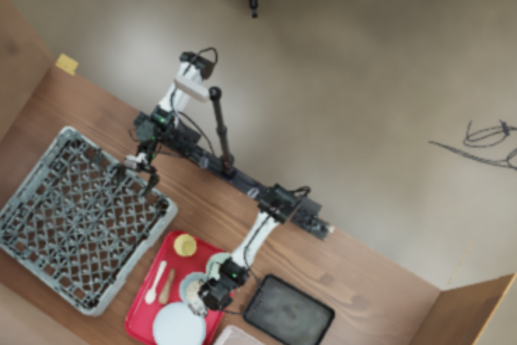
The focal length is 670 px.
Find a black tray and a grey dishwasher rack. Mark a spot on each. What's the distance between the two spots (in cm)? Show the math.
Black tray: pixel (307, 320), depth ~ 228.8 cm
Grey dishwasher rack: pixel (34, 184), depth ~ 243.7 cm
Gap in the image plane ~ 107.7 cm
Depth gap = 243.7 - 228.8 = 14.9 cm
Straight-line distance = sqrt(gap in the image plane**2 + depth gap**2) = sqrt(107.7**2 + 14.9**2) = 108.7 cm
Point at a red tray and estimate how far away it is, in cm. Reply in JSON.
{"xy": [133, 327], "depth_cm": 235.9}
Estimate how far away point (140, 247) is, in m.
2.295
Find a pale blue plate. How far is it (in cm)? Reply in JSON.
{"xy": [180, 327], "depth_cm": 233.4}
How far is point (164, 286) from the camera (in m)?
2.340
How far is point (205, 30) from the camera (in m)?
3.292
